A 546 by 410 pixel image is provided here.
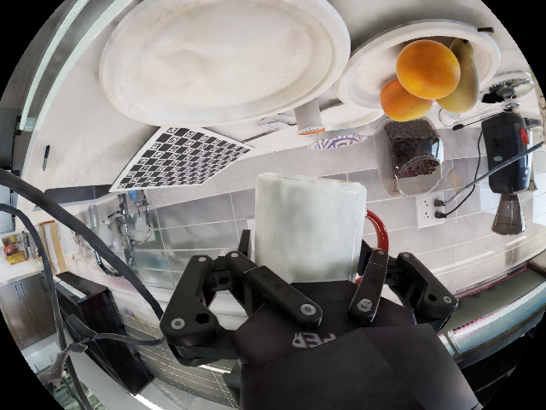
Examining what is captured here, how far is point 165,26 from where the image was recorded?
0.080 m

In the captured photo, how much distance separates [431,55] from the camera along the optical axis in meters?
0.092

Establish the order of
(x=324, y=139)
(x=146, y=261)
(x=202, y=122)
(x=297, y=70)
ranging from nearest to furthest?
(x=297, y=70), (x=202, y=122), (x=324, y=139), (x=146, y=261)

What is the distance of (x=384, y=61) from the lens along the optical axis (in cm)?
14.9

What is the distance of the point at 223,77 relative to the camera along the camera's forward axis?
167 mm

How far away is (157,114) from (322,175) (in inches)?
19.68

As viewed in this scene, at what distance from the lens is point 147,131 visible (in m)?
0.244

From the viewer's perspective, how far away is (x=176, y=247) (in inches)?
31.62

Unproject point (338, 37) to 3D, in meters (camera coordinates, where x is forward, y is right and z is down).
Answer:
(0.104, 0.047, -0.120)

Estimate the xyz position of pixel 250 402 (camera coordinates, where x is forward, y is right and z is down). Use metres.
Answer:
(0.034, -0.006, 0.051)

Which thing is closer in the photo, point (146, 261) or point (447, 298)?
point (447, 298)

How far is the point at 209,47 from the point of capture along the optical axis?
118mm

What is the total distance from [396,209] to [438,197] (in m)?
0.165

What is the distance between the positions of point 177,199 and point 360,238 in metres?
0.773

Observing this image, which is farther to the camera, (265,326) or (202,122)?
(202,122)

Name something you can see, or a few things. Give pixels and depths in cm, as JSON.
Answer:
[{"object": "checkered marker board", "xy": [172, 150], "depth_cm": 29.6}, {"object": "tangerine", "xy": [424, 76], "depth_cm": 10.7}, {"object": "jar", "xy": [413, 162], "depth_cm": 32.0}, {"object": "small cup", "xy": [309, 123], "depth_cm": 25.6}]

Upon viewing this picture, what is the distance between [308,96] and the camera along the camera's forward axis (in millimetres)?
208

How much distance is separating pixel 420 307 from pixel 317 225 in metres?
0.072
